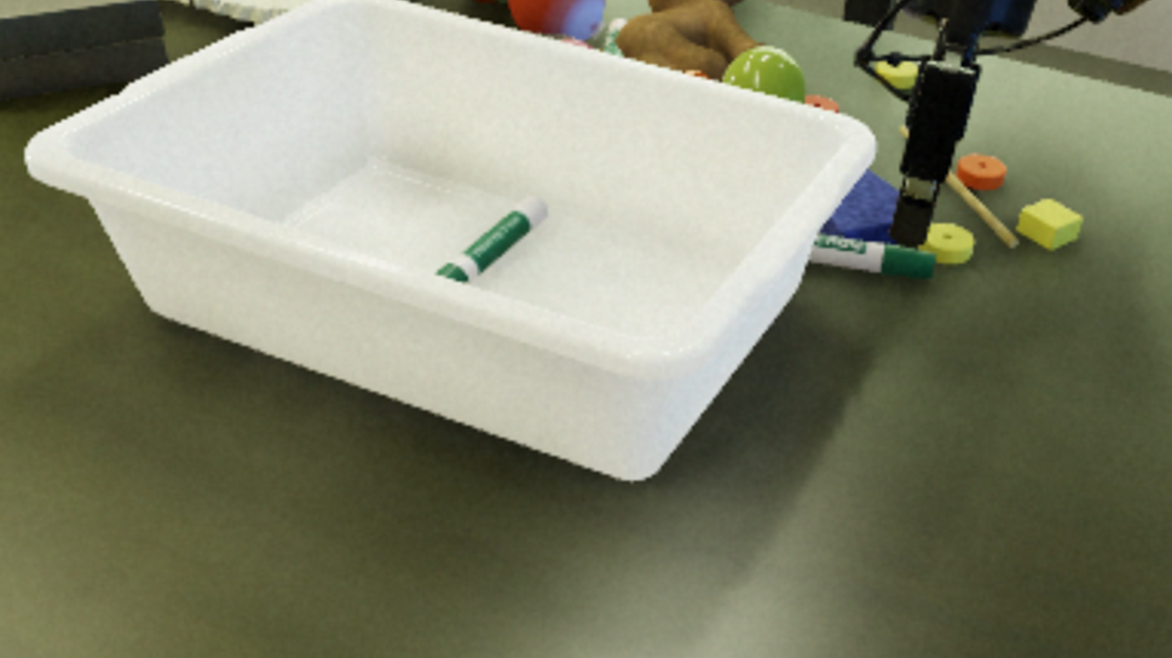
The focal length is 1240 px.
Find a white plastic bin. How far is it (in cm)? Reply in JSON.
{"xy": [344, 111], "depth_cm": 79.0}
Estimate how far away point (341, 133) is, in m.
0.791
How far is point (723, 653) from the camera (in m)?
0.532
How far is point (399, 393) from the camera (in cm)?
62.7
